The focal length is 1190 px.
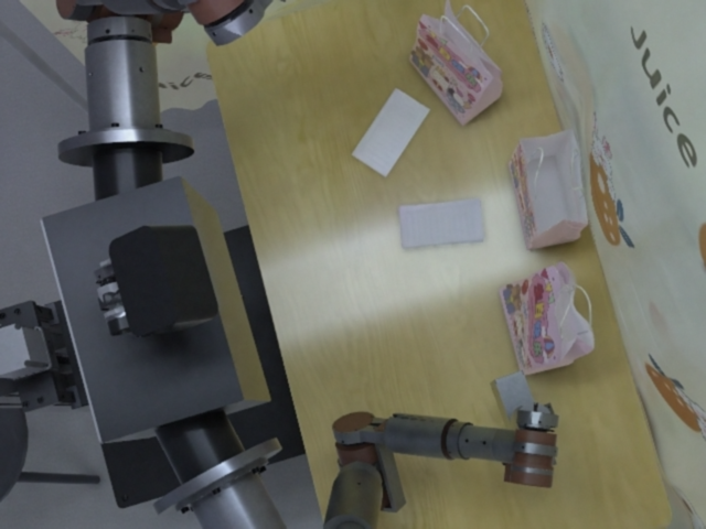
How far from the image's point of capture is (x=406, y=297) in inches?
78.48

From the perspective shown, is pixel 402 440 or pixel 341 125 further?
pixel 341 125

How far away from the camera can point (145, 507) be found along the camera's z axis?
2.71 m

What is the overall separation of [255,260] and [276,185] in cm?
38.3

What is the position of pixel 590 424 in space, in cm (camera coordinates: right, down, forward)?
(38.9, 26.3, 195.3)

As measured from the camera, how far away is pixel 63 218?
1455 mm

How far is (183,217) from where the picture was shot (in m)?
1.45

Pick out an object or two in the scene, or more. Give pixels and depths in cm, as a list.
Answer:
- white paper slip (423, 234): 200.0 cm
- pink paper bag (546, 189): 200.1 cm

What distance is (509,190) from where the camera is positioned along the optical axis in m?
2.01

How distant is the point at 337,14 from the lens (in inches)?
81.02

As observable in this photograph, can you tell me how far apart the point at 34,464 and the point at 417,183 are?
125.5 cm

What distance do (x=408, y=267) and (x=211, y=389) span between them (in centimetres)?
65.1

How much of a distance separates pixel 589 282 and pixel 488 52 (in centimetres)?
42.8

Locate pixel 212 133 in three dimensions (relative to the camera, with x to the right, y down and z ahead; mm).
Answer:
(-331, -307, 2806)

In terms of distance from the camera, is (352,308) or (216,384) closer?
(216,384)

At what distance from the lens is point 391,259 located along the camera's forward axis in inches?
78.83

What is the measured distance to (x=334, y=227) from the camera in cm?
201.4

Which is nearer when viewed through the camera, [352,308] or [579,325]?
[579,325]
